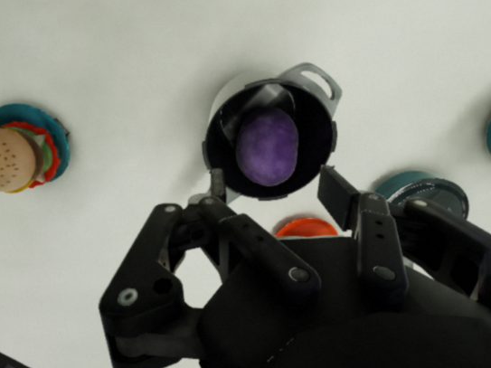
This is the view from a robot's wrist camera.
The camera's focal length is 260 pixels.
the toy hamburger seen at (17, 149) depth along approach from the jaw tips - 0.09 meters
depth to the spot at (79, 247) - 0.37 meters
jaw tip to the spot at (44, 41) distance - 0.28 meters
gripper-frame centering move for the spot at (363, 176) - right: 0.16 meters and down: 0.07 meters
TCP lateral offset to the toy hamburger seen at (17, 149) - left: 0.23 meters
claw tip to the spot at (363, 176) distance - 0.22 meters
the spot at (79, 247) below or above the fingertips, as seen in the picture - below
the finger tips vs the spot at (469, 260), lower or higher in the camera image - higher
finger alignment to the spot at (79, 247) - left: 0.23 meters and down: 0.18 meters
